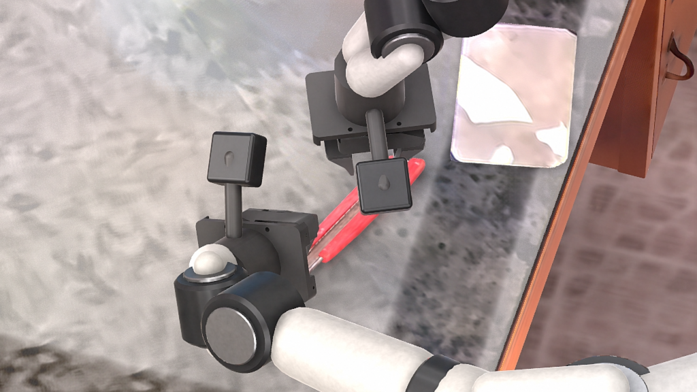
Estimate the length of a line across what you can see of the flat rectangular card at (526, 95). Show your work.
Physical size ≈ 10.2 cm
Opposite edges: (456, 90), (572, 99)
Size in the image = √((572 − 456)² + (99 − 90)²) = 116 px
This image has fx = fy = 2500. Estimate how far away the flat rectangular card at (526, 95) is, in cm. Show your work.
Distance from the camera = focal length × physical size / size in the image = 2500 × 10.2 / 116 = 219.8 cm
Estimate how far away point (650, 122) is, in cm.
262.7
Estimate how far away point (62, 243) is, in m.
2.150
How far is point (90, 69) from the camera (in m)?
2.250
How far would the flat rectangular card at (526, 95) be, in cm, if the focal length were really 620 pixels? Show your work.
Distance from the camera = focal length × physical size / size in the image = 620 × 10.2 / 116 = 54.5 cm
